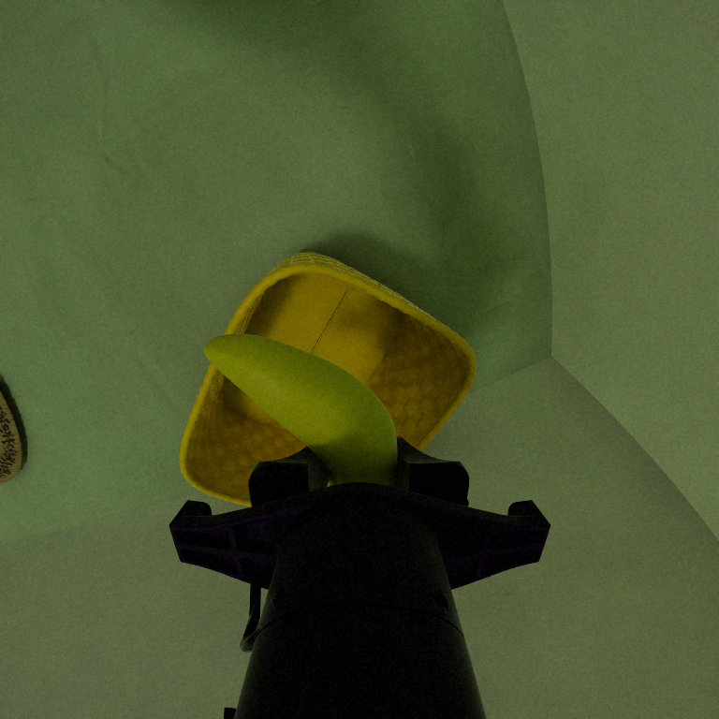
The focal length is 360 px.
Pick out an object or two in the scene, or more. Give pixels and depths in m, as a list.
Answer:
- banana (275, 372): 0.124 m

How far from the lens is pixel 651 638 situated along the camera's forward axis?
147 millimetres

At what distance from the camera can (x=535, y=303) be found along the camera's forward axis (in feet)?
1.21

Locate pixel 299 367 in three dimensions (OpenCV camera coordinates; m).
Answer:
(-0.022, 0.003, 0.130)

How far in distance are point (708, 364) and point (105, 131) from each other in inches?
19.00

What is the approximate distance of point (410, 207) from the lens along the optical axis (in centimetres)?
28.5

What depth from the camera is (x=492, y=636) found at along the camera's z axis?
20.5 centimetres

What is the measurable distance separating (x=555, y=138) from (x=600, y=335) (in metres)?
0.19

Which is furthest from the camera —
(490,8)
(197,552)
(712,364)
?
(490,8)

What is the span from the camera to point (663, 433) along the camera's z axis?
0.784 feet

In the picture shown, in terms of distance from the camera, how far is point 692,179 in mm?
134

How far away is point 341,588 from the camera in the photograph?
7.1 cm

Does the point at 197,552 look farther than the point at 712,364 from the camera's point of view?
No

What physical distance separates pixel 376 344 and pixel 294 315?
85mm

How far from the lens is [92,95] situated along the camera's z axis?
6.72 inches

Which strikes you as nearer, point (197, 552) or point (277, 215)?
point (197, 552)

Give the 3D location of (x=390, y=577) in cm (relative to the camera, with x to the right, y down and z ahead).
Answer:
(0.7, 5.2, 7.5)

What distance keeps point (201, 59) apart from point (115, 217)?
14.3 centimetres
